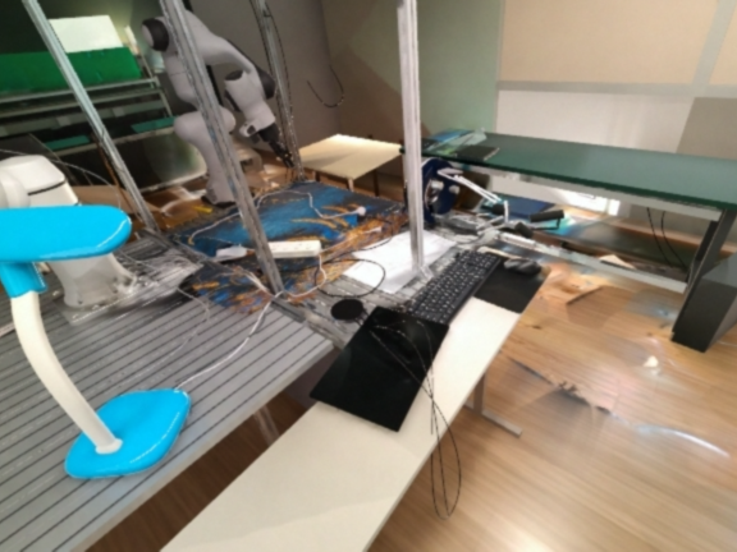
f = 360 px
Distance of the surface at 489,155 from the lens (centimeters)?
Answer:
206
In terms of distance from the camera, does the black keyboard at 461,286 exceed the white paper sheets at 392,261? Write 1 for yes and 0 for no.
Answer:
0
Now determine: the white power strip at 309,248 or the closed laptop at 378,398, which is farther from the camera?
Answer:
white power strip
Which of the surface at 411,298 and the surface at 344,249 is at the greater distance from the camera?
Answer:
surface at 344,249
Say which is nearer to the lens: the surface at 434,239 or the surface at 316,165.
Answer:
surface at 434,239
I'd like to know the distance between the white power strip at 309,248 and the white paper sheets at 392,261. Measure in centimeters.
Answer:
31
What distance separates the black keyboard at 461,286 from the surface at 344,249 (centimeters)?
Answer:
48
